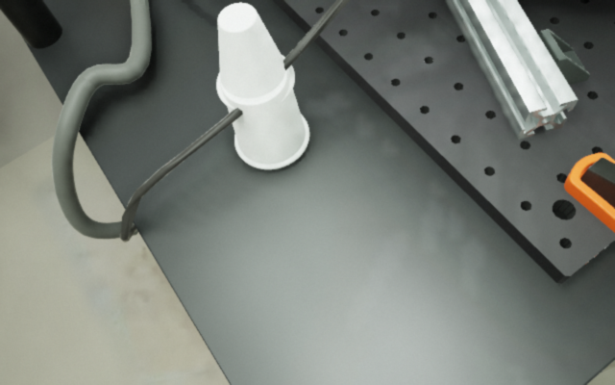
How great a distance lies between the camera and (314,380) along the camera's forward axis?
246 mm

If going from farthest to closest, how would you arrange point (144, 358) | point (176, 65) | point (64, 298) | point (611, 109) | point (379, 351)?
1. point (64, 298)
2. point (144, 358)
3. point (176, 65)
4. point (611, 109)
5. point (379, 351)

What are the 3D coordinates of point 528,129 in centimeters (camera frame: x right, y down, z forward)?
(11.6, -3.3, 27.4)

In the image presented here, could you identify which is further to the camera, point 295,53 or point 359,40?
point 359,40

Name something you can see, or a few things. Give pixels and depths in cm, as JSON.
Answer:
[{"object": "paper cups", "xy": [262, 116], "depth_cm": 26.0}, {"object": "cable", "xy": [138, 49], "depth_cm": 32.8}, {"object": "small white cup", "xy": [248, 41], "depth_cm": 22.9}]

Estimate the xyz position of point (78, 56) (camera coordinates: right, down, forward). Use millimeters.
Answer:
(-158, -94, 358)

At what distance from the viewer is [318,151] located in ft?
0.995

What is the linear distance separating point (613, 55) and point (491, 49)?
7.7 cm

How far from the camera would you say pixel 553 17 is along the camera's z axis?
315mm

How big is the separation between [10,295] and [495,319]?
1.197 meters

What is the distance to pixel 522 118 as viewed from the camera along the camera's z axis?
0.911 ft

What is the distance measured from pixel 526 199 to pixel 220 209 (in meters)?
0.163

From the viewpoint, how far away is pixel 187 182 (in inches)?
11.94

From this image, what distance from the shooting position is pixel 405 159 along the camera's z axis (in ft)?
0.967

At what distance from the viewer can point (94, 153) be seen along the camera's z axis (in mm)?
320

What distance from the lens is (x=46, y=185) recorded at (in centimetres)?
128.7

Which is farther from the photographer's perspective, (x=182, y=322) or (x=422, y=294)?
(x=182, y=322)
